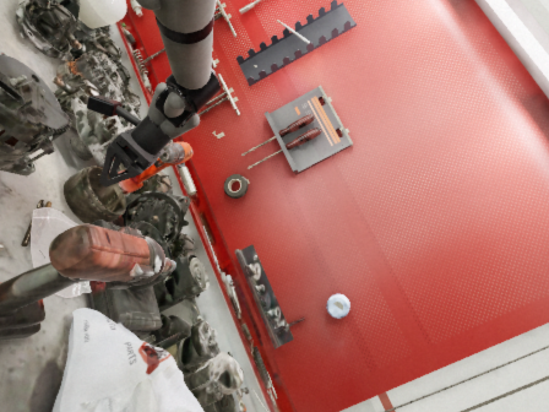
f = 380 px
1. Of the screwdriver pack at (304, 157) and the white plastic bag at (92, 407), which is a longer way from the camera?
screwdriver pack
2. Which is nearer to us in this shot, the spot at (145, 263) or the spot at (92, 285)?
spot at (145, 263)
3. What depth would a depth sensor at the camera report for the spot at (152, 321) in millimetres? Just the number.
708
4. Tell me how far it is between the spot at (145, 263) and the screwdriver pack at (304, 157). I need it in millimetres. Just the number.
582
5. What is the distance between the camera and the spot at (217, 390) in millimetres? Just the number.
717
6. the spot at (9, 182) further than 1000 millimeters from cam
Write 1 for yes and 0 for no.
0
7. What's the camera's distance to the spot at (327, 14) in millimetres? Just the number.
1041
